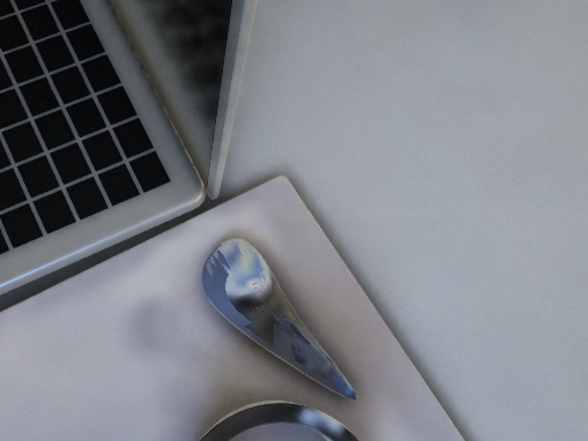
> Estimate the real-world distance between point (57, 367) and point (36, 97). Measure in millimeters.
143 millimeters
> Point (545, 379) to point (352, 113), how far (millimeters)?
183 millimeters
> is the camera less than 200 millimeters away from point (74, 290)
no
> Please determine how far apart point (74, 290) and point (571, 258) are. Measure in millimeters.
272 millimeters
